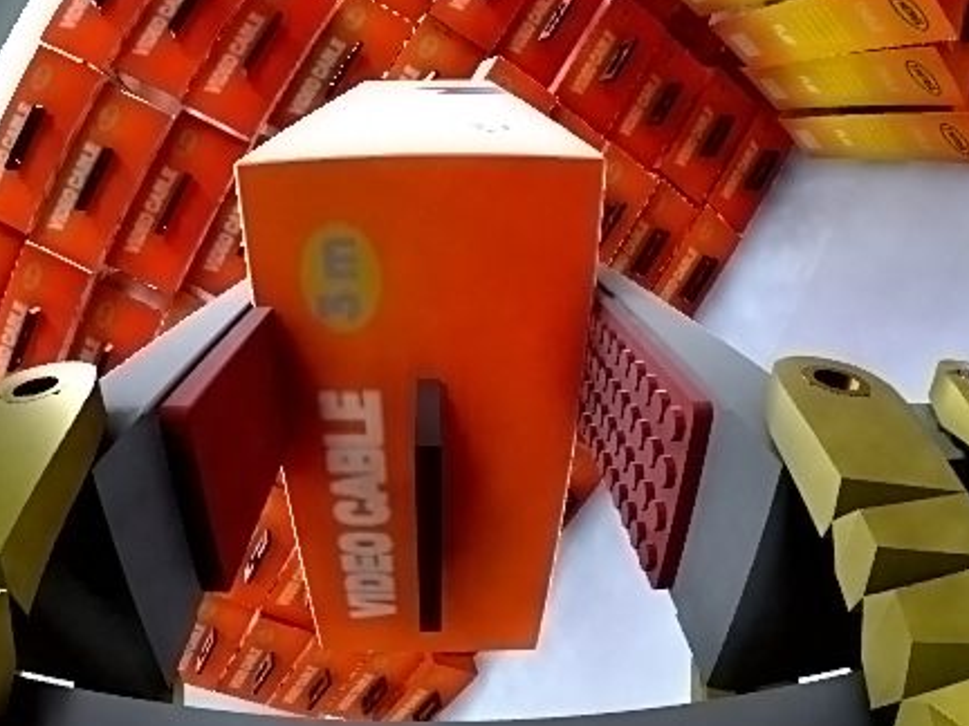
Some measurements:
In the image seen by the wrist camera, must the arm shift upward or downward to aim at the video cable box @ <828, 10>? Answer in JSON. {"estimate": "up"}
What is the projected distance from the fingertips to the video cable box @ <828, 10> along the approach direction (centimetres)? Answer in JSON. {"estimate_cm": 20.0}
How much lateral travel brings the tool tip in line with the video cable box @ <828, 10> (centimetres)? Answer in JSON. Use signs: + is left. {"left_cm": -21.2}
